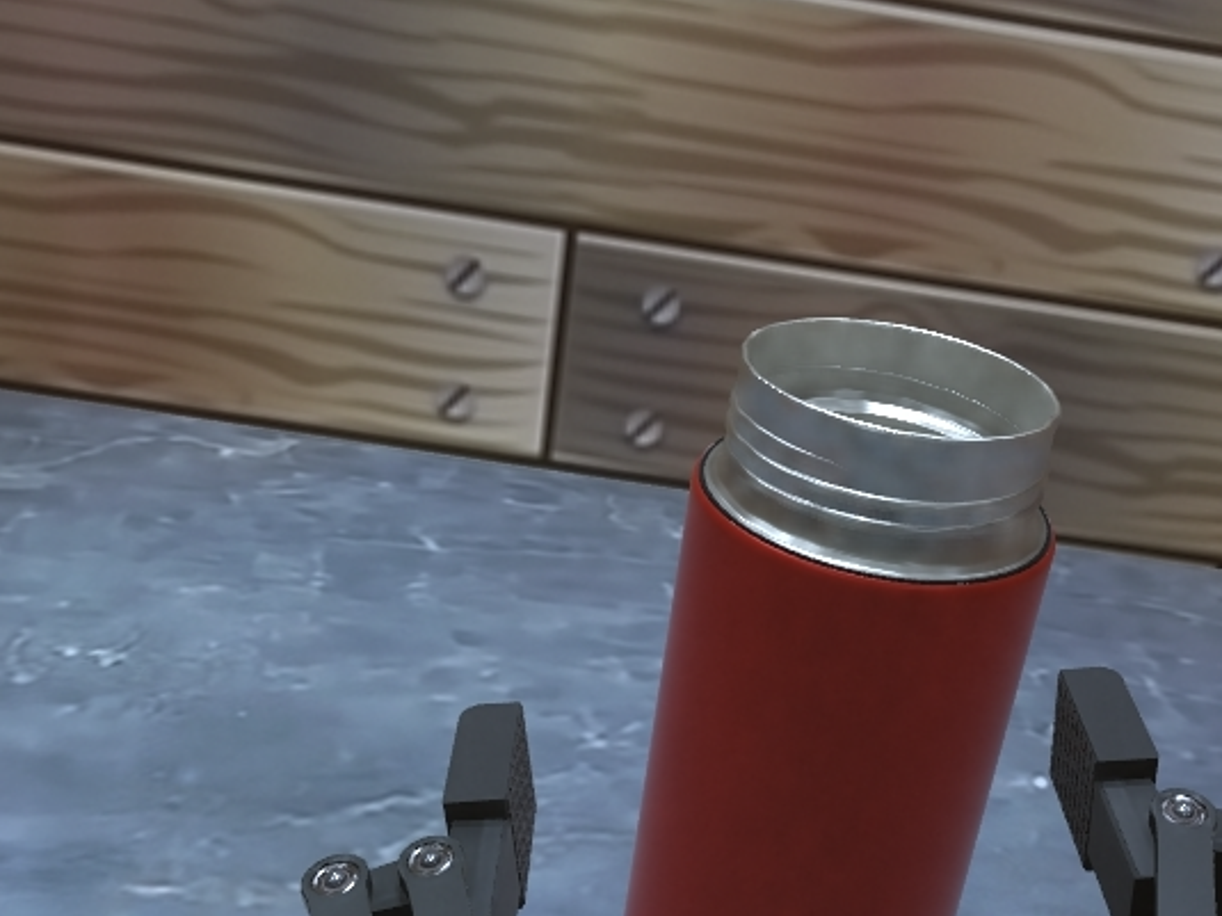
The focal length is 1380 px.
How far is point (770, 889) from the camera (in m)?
0.241
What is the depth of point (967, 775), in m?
0.241
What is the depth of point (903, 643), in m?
0.221
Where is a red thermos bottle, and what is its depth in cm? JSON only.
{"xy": [793, 659], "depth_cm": 22.4}
